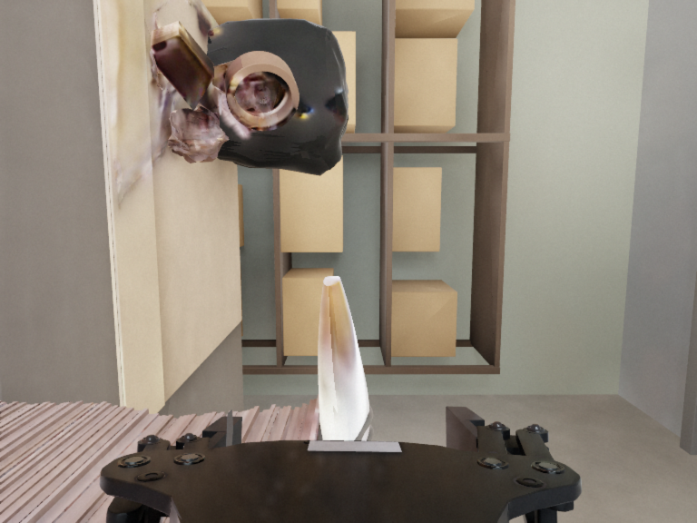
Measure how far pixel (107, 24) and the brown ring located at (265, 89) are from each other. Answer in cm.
21.2 centimeters.
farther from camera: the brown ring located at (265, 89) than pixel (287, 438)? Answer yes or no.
Yes.
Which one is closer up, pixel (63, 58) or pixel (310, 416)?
Pixel (310, 416).
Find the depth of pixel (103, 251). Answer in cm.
46.9 centimeters.
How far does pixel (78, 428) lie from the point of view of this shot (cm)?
26.6 centimeters.
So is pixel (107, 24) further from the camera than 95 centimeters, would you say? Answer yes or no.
No.
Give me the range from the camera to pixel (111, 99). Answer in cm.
47.1 centimeters.
